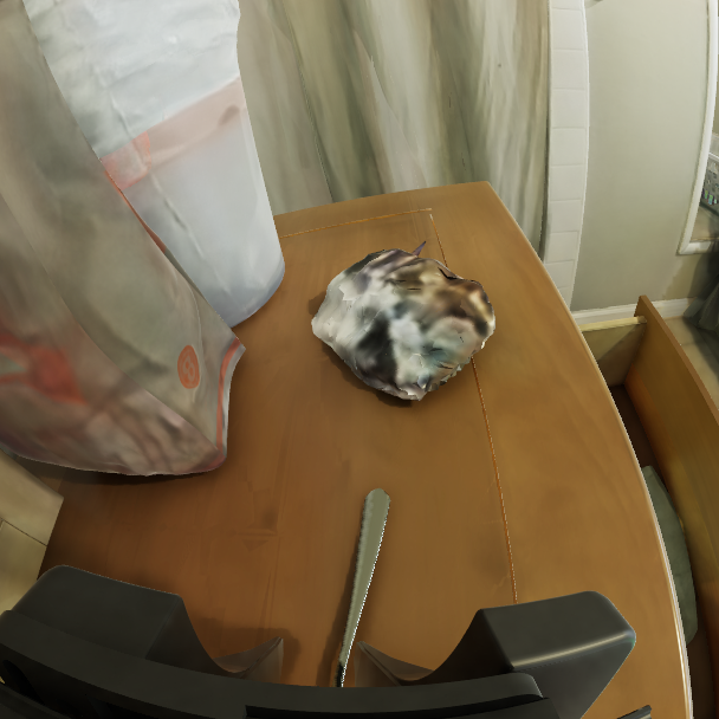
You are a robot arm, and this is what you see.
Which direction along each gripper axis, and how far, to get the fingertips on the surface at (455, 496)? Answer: Right by 2.7 inches / up by 1.0 inches / forward by 2.9 inches
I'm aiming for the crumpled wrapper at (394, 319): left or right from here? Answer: right
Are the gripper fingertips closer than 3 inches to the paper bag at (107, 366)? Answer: No
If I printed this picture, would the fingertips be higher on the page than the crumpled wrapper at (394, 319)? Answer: No
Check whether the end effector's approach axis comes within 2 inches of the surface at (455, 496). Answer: No
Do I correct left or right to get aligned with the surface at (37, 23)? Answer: left
